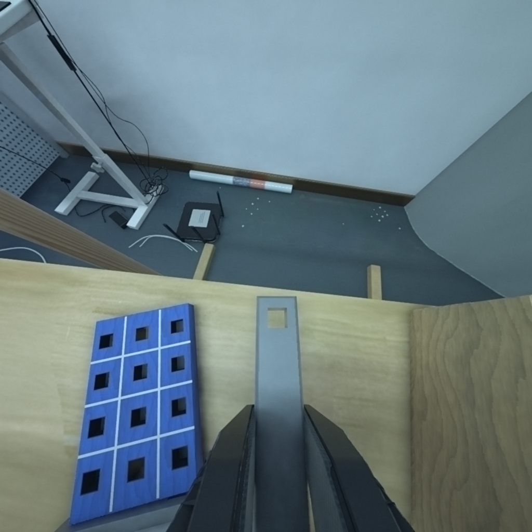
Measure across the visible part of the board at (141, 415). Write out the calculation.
Physical size ≈ 6.5 cm
Edge pixels: (84, 408), (200, 423)
Apparent size = √((200 - 84)² + (423 - 408)²) = 117 px
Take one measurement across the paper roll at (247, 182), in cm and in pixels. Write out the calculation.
Physical size ≈ 60.5 cm
Edge pixels: (189, 174), (291, 189)
Apparent size = √((291 - 189)² + (189 - 174)²) = 103 px
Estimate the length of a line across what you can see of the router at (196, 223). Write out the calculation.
Physical size ≈ 28.0 cm
Edge pixels: (171, 232), (223, 214)
Apparent size = √((223 - 171)² + (232 - 214)²) = 55 px
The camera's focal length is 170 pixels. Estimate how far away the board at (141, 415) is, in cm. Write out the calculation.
Depth = focal length × physical size / apparent size = 170 × 6.5 / 117 = 9.4 cm
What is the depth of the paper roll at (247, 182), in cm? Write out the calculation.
Depth = focal length × physical size / apparent size = 170 × 60.5 / 103 = 99.9 cm
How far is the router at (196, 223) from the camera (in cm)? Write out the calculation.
Depth = focal length × physical size / apparent size = 170 × 28.0 / 55 = 86.5 cm
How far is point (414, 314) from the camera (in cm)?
12.1
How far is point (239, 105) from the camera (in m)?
0.692
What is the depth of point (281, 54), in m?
0.545
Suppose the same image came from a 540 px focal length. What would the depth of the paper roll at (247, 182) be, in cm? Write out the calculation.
Depth = focal length × physical size / apparent size = 540 × 60.5 / 103 = 317.2 cm
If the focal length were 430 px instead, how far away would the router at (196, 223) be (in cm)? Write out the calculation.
Depth = focal length × physical size / apparent size = 430 × 28.0 / 55 = 218.9 cm
